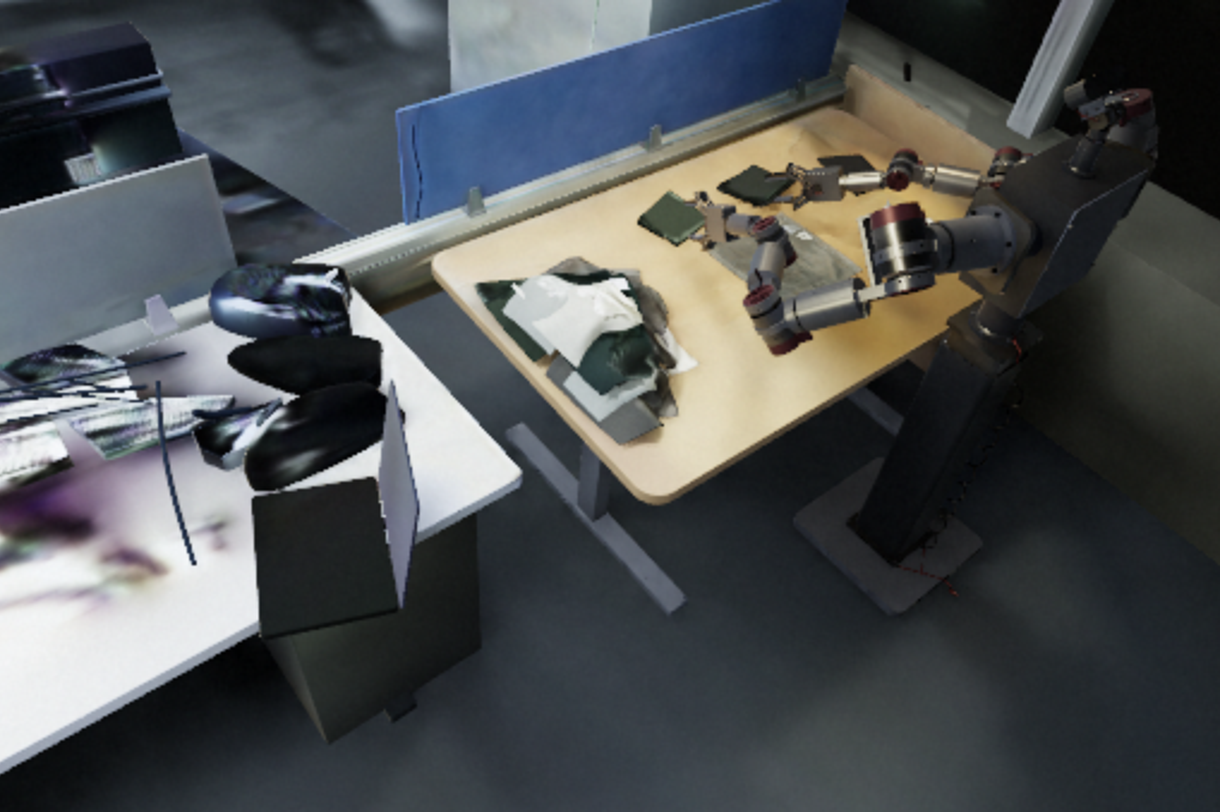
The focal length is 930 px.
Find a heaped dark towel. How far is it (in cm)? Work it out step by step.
Position in the image: (602, 374)
Endpoints: (577, 373), (651, 346)
Apparent span = √((651 − 577)² + (373 − 346)²) = 79 px
Real span ≈ 17.3 cm
Distance = focal length × real span ÷ apparent span = 930 × 17.3 ÷ 79 = 203.7 cm
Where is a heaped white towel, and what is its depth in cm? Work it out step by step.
Position in the image: (593, 310)
Endpoints: (551, 343), (623, 294)
Apparent span = √((623 − 551)² + (343 − 294)²) = 87 px
Real span ≈ 19.3 cm
Distance = focal length × real span ÷ apparent span = 930 × 19.3 ÷ 87 = 206.3 cm
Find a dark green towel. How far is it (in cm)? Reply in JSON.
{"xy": [492, 293], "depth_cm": 219.7}
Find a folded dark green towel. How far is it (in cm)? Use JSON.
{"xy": [744, 188], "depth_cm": 260.2}
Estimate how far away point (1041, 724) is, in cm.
244.7
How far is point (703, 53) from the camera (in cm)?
250.1
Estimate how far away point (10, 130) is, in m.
2.155
